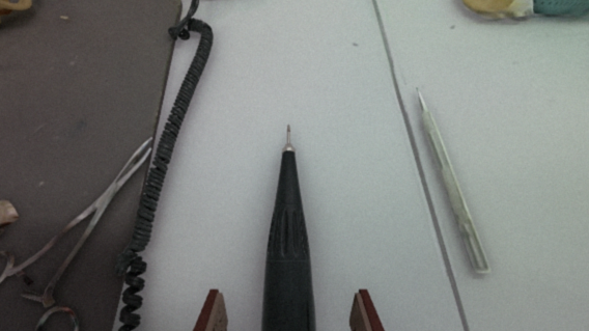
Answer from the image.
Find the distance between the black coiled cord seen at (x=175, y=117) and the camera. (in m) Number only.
0.160

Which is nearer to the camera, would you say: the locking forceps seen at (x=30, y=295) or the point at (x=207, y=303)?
point at (x=207, y=303)

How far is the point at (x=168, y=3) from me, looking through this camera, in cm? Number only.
21.3

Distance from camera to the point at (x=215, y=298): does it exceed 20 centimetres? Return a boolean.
false

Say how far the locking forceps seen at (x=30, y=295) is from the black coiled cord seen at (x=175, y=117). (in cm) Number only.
13.5

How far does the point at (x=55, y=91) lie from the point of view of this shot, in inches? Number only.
6.8

